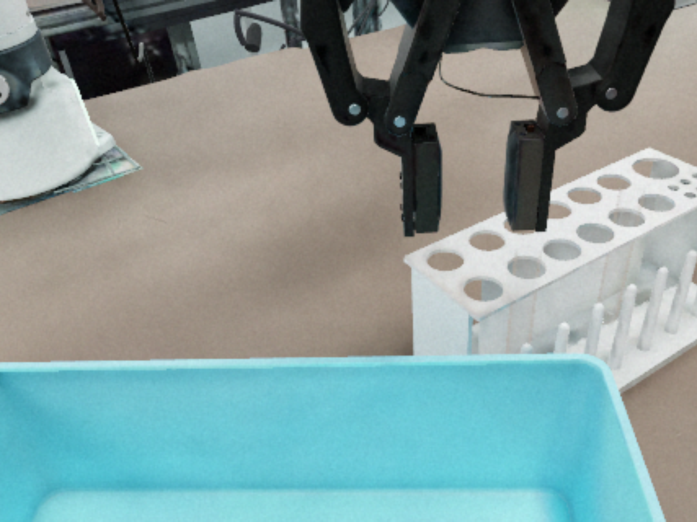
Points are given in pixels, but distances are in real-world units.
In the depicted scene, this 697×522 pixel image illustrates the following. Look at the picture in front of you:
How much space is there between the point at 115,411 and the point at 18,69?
1.399 ft

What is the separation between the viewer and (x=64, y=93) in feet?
2.245

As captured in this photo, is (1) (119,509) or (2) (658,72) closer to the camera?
(1) (119,509)

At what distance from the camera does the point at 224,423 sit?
347 mm

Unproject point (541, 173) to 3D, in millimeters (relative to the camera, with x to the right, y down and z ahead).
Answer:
(83, -38, 279)

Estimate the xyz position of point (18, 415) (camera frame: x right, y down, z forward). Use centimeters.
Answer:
(-17.7, 8.3, 35.3)

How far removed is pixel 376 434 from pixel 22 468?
198 mm

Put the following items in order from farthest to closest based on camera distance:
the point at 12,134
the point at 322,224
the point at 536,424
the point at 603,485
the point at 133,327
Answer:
the point at 12,134
the point at 322,224
the point at 133,327
the point at 536,424
the point at 603,485

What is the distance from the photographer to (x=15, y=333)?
1.673 feet

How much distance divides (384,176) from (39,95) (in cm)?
35.3

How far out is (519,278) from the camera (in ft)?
1.197

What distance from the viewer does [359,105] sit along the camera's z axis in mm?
260

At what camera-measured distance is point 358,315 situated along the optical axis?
0.494 meters

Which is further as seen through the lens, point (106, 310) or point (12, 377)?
point (106, 310)

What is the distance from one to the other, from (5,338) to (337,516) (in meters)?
0.308

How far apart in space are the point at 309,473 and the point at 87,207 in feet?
1.369

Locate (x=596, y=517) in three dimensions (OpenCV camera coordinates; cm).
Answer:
(11.7, 12.1, 30.5)

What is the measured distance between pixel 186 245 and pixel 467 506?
348mm

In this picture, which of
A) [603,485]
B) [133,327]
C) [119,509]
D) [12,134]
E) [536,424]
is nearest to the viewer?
[603,485]

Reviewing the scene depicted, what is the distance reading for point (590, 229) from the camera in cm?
41.8

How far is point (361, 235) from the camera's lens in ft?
1.904

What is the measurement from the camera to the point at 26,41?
0.630m

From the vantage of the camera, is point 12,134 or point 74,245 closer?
point 74,245
